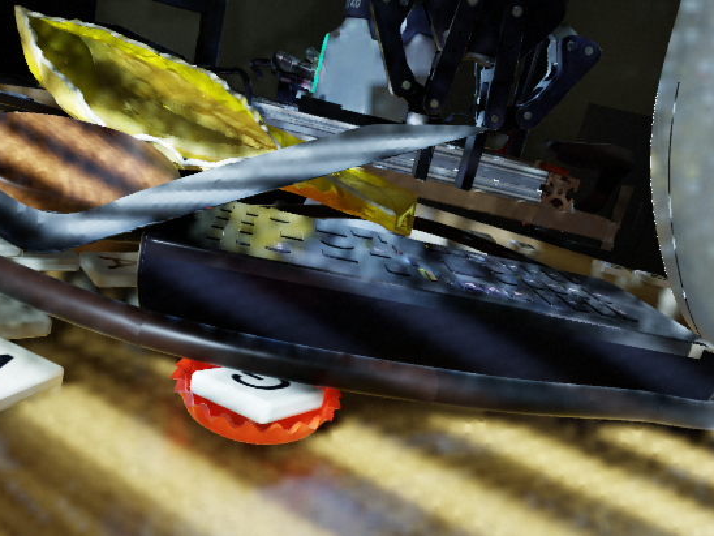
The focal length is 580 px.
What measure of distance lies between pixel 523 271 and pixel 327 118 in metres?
0.524

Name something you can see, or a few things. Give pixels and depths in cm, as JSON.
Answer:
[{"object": "black spatula", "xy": [265, 172], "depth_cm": 14.7}, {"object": "black cable", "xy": [399, 376], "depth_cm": 11.4}]

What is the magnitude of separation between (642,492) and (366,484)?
63mm

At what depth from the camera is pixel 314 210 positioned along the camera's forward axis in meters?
0.284

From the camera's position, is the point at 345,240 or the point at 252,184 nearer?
the point at 252,184

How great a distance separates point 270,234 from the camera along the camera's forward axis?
15.3 cm

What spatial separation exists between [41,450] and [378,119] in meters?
0.615

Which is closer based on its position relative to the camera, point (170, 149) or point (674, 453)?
point (674, 453)

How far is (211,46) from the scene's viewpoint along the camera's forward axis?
900mm

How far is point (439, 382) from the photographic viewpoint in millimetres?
116

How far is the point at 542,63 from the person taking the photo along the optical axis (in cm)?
88.6

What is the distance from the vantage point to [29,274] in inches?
4.70

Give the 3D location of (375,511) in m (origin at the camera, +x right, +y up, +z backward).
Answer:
(0.003, -0.041, -0.098)

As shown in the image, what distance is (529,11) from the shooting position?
0.313 m

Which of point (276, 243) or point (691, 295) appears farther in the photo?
point (691, 295)

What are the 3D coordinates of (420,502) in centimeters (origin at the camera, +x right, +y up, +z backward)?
(1.1, -4.1, -10.3)

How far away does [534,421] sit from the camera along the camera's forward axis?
14.3cm

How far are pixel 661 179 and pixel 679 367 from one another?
5.7 cm
